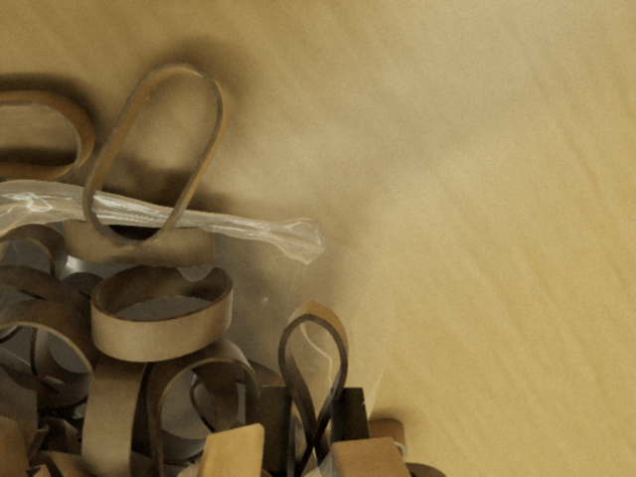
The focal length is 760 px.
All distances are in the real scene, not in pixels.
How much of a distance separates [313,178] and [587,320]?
97 mm

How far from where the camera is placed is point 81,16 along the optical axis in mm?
202

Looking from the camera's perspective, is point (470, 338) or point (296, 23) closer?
point (296, 23)

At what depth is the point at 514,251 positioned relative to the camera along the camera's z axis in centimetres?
22.8

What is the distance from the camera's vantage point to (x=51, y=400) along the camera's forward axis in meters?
0.225

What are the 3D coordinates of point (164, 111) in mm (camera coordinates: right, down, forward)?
(-43, -35, 212)

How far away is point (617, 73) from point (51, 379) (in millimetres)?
188

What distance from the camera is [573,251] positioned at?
22.7 centimetres

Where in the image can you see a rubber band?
[186,338]

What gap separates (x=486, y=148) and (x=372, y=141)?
32mm

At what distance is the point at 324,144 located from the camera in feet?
0.706

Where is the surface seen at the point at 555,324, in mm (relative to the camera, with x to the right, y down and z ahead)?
(74, 27, 237)

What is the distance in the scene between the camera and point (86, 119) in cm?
21.0

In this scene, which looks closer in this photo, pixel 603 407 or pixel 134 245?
pixel 134 245

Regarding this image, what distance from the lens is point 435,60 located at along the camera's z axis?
0.673 ft

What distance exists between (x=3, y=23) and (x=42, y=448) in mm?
117

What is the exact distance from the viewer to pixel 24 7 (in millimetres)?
201

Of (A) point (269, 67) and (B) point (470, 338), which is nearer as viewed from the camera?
(A) point (269, 67)
